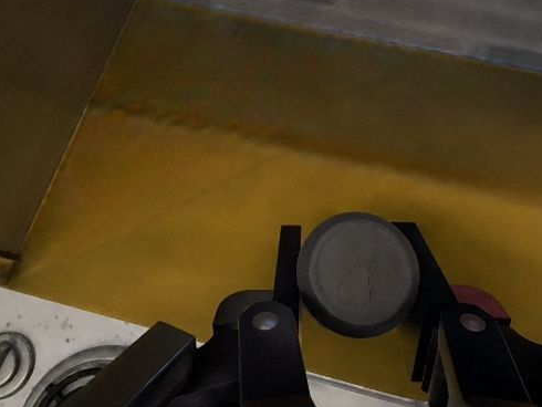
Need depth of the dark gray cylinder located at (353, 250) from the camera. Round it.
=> 0.09 metres
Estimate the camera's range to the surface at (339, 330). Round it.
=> 0.09 metres
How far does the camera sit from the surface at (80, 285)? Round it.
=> 0.16 metres
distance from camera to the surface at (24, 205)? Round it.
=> 0.16 metres
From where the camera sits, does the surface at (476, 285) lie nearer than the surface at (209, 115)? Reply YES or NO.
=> YES
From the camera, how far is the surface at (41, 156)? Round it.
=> 0.16 metres
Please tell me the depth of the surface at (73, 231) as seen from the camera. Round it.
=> 0.17 metres
